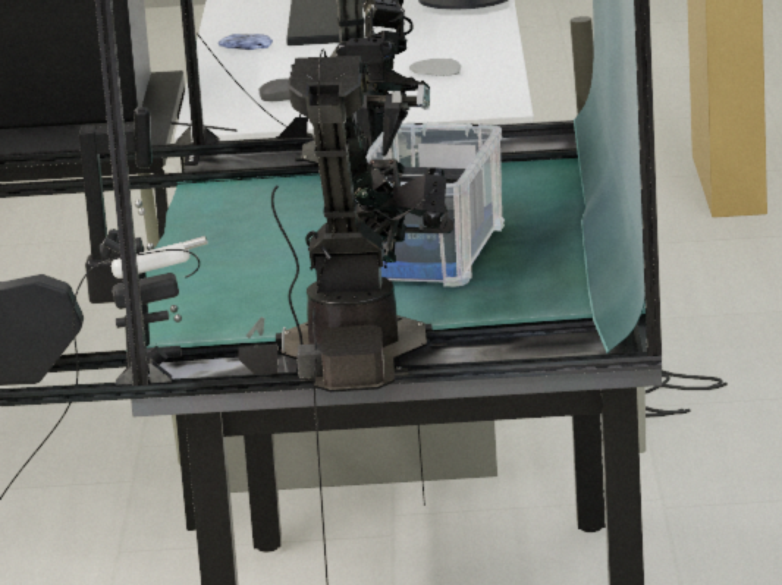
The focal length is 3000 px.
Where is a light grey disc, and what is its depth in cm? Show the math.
Location: (436, 68)
Edge pixels: (409, 67), (460, 67)
Span in the image = 460 - 409 = 51 px
Real span ~ 10.0 cm
Depth = focal length * real span / span in the image = 3000 * 10.0 / 51 = 588.2 cm
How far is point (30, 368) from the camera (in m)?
4.266
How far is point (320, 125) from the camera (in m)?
4.001
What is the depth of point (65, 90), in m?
5.483
